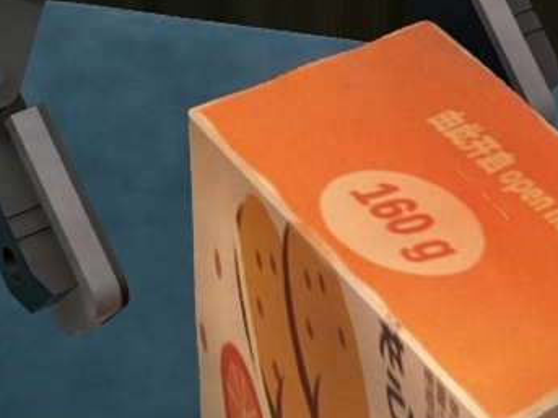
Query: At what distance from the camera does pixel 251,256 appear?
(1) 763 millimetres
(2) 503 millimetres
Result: (2) 503 millimetres
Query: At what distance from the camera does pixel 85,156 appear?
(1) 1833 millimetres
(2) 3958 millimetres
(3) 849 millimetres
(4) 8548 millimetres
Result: (3) 849 millimetres
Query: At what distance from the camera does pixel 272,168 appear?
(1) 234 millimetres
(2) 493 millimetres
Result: (2) 493 millimetres
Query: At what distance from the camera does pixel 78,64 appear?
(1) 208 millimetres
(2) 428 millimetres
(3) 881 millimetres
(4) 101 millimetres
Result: (3) 881 millimetres
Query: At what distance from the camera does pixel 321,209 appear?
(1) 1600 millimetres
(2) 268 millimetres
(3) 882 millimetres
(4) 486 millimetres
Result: (4) 486 millimetres
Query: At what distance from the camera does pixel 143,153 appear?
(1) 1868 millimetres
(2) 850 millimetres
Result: (2) 850 millimetres
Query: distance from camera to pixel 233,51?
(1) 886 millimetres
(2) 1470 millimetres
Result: (1) 886 millimetres
